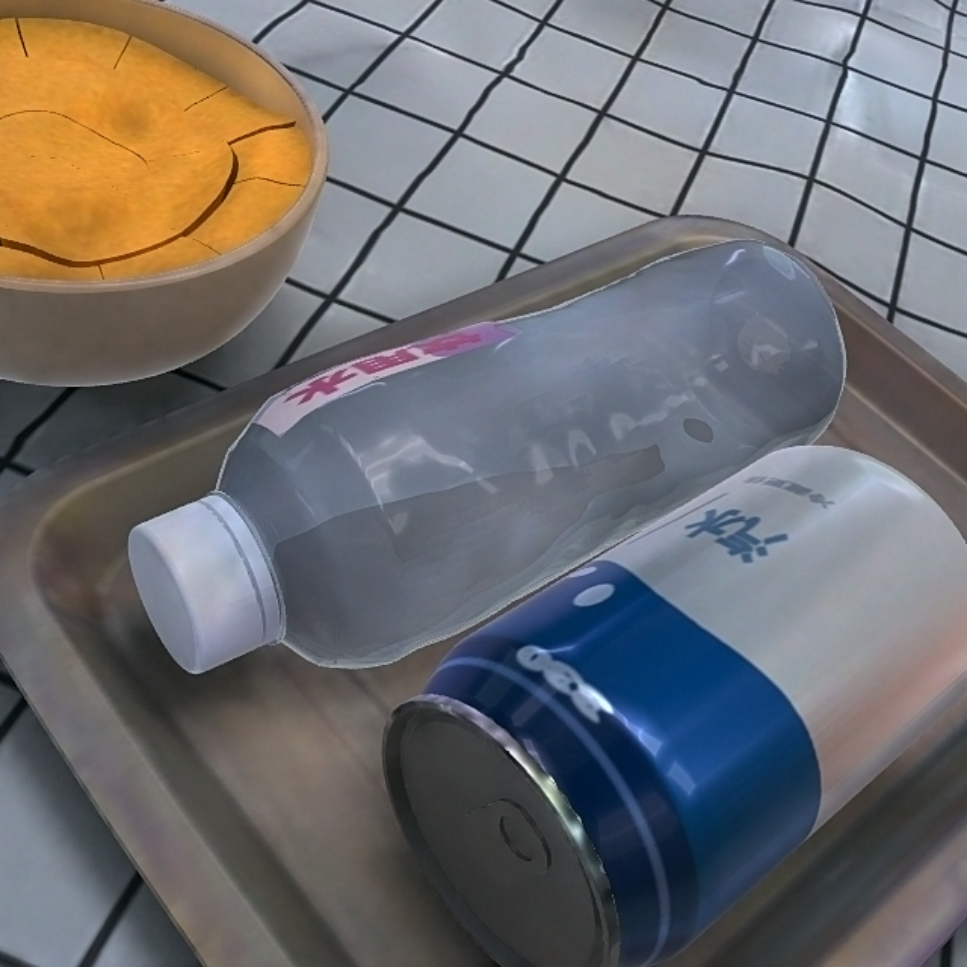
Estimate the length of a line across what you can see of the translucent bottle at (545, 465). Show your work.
True span ≈ 5.4 cm
Endpoints: (482, 321), (587, 559)
Apparent span = √((587 - 482)² + (559 - 321)²) = 260 px
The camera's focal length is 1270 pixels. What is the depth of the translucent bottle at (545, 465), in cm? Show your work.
Depth = focal length · true span / apparent span = 1270 · 5.4 / 260 = 26.4 cm
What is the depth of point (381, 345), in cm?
31.2
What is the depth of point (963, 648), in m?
0.235
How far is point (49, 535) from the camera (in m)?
0.256
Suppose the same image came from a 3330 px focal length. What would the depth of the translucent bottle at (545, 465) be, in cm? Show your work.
Depth = focal length · true span / apparent span = 3330 · 5.4 / 260 = 69.2 cm
